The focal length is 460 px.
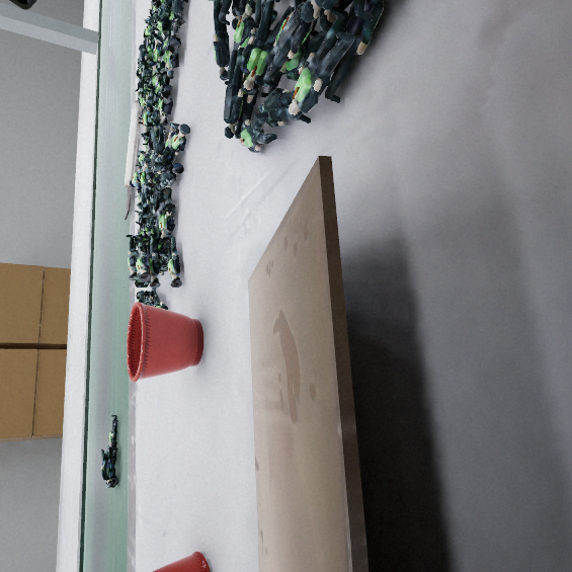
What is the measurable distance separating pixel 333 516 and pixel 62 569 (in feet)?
3.191

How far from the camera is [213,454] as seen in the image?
8.28 inches

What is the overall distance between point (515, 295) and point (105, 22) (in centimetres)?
97.5

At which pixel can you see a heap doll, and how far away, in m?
(319, 77), 0.131 m

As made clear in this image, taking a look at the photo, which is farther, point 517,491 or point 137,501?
point 137,501

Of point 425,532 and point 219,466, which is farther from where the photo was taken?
point 219,466

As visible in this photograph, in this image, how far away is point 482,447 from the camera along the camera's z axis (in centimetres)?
8.9

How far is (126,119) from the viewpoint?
1.793 ft

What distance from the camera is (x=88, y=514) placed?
602 mm

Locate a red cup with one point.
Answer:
[179, 336]

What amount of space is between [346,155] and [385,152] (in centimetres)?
1.7

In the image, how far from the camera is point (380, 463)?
0.371ft

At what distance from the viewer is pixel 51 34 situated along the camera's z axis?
874 mm

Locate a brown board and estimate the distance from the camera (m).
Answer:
[317, 561], 0.090 m

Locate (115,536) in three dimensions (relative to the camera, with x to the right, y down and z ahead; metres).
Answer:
(-0.158, 0.233, 0.427)

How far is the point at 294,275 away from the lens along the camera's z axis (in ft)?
0.358

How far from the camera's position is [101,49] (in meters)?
0.881

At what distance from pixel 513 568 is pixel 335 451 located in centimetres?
3.7

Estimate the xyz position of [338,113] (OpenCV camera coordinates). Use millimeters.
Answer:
(16, -51, 140)

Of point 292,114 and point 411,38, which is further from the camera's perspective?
point 292,114
